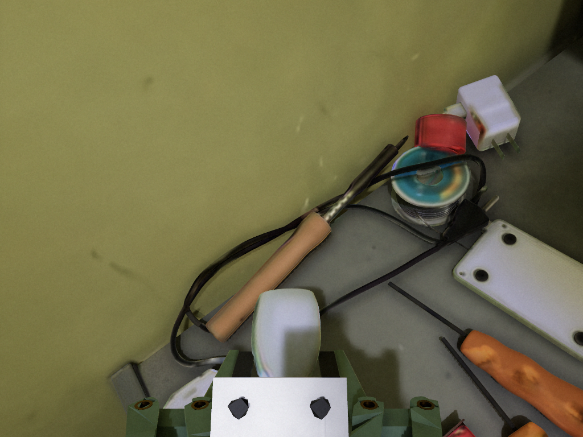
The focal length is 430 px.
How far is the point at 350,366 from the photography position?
0.19 metres

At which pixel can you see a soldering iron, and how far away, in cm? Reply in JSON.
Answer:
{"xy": [257, 283], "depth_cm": 30.7}

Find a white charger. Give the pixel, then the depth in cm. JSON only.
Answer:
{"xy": [487, 115], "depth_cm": 32.6}

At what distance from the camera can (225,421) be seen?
84 mm

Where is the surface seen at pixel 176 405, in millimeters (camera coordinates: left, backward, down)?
(74, -277, 121)

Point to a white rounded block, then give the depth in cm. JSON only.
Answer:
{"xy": [275, 340], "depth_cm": 19.7}

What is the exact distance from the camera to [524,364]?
0.807 ft

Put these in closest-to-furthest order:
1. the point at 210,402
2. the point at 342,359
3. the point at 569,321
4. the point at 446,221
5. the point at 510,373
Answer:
the point at 210,402
the point at 342,359
the point at 510,373
the point at 569,321
the point at 446,221

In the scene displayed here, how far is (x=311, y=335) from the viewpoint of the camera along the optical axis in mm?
199

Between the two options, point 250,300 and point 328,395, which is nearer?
point 328,395

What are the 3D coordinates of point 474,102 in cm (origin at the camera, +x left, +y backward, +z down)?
(-14.1, -33.0, -8.9)

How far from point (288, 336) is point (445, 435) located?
11.7 centimetres

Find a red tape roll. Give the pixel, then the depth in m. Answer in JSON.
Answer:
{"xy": [447, 130], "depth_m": 0.321}

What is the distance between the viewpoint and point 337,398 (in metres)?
0.09

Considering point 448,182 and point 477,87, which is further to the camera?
point 477,87

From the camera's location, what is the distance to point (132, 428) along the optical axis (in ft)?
0.44

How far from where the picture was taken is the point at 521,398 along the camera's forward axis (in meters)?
0.25

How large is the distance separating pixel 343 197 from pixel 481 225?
0.10m

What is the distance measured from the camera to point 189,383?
280 mm

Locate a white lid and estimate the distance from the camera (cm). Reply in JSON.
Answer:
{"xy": [520, 268], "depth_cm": 29.0}

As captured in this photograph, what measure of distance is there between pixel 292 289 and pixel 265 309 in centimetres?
1.7

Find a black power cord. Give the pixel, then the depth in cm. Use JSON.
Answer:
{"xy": [467, 218], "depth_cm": 30.3}

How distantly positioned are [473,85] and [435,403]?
0.27 metres
